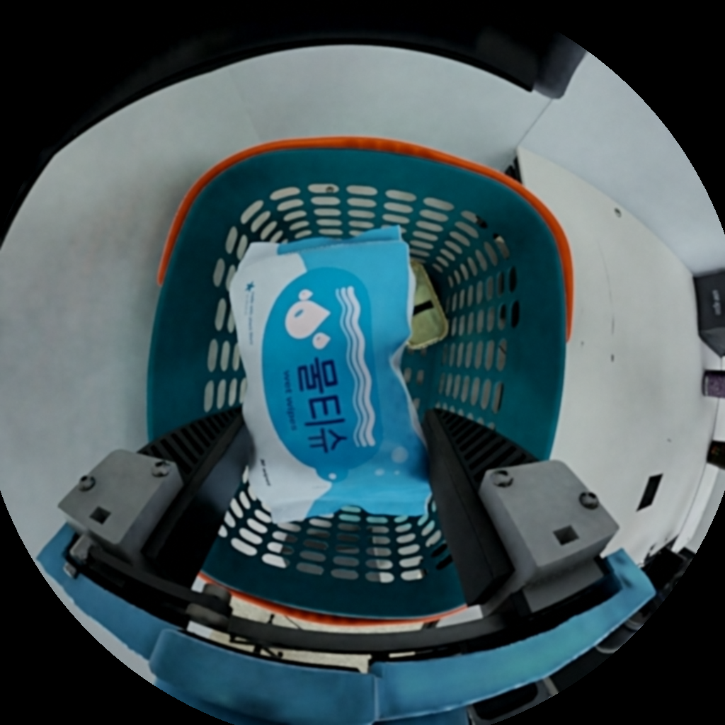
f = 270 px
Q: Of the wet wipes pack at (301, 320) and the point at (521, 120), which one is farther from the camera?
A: The point at (521, 120).
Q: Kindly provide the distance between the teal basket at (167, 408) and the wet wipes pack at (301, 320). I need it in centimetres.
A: Approximately 12.9 centimeters.
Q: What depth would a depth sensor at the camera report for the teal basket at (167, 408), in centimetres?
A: Approximately 14.2 centimeters.
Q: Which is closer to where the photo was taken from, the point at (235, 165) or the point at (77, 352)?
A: The point at (77, 352).
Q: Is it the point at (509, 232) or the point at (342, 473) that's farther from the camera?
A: The point at (509, 232).
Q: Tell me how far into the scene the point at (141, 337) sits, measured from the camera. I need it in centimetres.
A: Approximately 15.2 centimeters.
